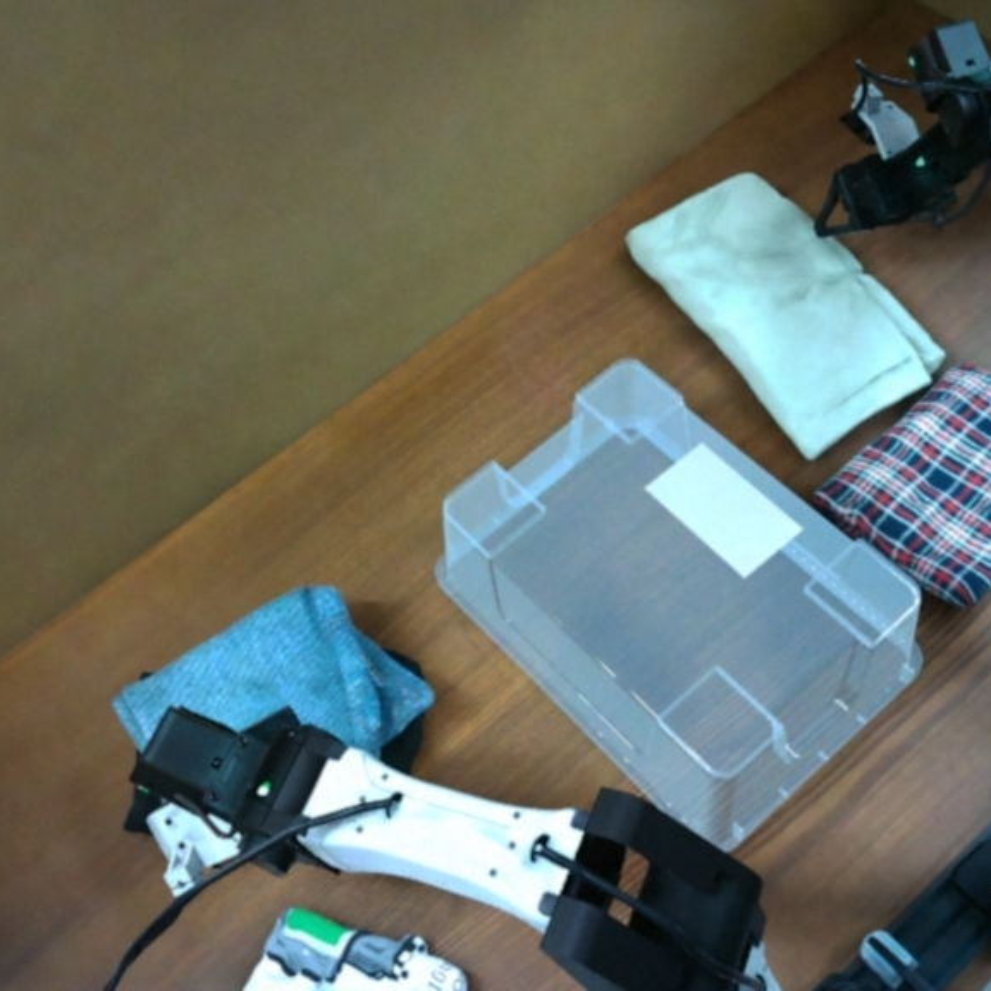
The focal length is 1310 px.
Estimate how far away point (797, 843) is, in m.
1.122
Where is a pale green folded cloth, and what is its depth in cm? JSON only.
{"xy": [725, 279], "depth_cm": 140.1}
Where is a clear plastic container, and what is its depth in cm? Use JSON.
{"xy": [745, 690], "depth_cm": 106.3}
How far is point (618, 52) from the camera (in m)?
1.345
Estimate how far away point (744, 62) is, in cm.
151.2
